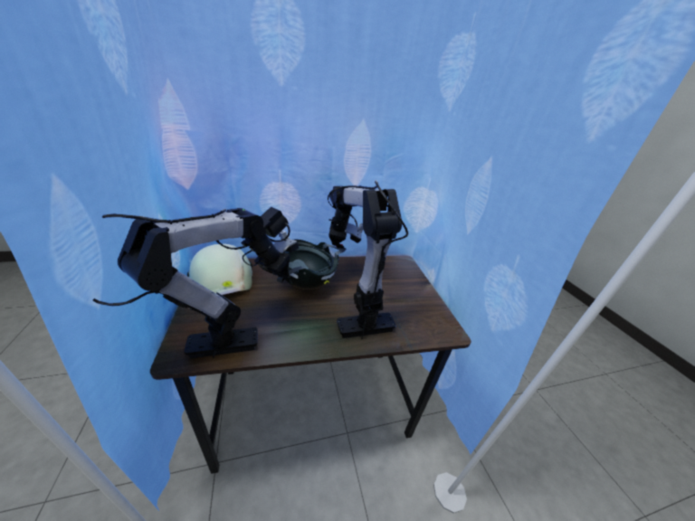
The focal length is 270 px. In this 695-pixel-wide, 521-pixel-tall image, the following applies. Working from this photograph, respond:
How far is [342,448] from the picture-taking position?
130.7 centimetres

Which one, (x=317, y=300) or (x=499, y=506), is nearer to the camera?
(x=317, y=300)

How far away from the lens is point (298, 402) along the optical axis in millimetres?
1468

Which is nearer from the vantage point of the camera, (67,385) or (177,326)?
(177,326)

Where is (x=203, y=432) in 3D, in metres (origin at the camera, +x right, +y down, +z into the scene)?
(-0.522, 0.623, 0.993)

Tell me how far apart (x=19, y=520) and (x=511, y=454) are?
2043 mm

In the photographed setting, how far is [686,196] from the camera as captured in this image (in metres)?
0.467

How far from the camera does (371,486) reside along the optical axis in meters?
1.195

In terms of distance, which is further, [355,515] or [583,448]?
[583,448]

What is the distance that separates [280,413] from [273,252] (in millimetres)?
1014

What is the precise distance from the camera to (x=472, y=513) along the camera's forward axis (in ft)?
3.778

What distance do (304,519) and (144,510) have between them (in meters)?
0.617

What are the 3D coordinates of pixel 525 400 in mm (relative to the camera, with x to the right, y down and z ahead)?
(518, 407, 799)

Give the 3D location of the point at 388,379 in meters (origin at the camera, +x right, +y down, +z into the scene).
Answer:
(0.246, 0.712, 1.641)

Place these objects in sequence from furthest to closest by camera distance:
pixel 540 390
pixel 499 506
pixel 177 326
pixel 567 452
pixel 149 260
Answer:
pixel 540 390 > pixel 567 452 > pixel 499 506 > pixel 177 326 > pixel 149 260

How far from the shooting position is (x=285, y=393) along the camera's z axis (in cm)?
150.2

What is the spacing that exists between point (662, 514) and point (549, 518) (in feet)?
1.786

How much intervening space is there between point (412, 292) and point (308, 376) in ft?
2.822

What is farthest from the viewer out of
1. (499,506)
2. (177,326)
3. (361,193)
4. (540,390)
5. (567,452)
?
(540,390)

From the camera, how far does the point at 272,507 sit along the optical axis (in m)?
1.102

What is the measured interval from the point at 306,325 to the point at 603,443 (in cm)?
174.1

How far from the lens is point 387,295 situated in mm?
1134

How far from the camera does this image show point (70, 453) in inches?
20.65
